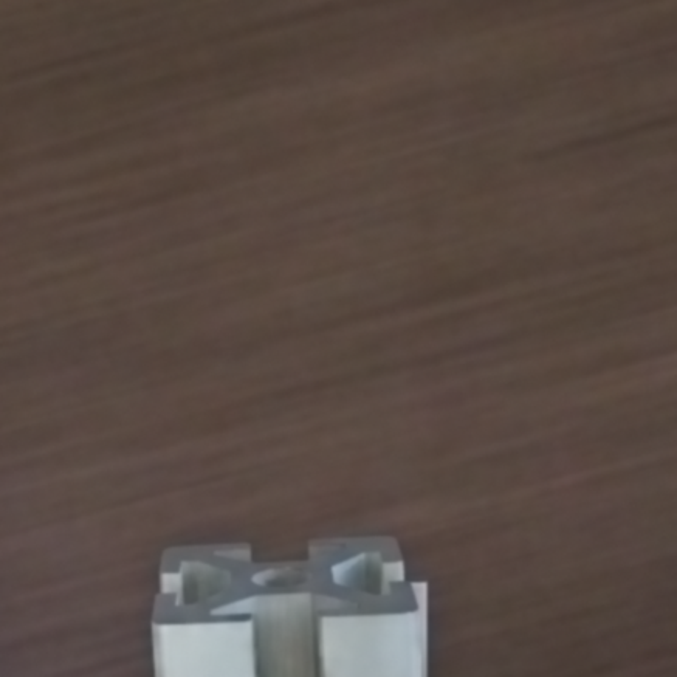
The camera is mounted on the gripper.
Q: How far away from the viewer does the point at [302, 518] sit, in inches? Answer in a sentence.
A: In camera coordinates, the point at [302, 518] has a depth of 7.8 inches.
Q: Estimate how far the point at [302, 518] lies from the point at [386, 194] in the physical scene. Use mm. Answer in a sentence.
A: In the real scene, the point at [386, 194] and the point at [302, 518] are separated by 40 millimeters, point to point.
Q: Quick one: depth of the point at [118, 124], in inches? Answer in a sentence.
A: Along the camera's viewing axis, the point at [118, 124] is 7.5 inches out.
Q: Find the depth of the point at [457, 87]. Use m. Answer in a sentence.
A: From where the picture was taken, the point at [457, 87] is about 0.194 meters away.
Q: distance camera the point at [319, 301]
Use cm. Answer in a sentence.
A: Along the camera's viewing axis, the point at [319, 301] is 19.5 centimeters out.
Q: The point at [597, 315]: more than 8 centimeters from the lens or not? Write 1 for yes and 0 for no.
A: 1
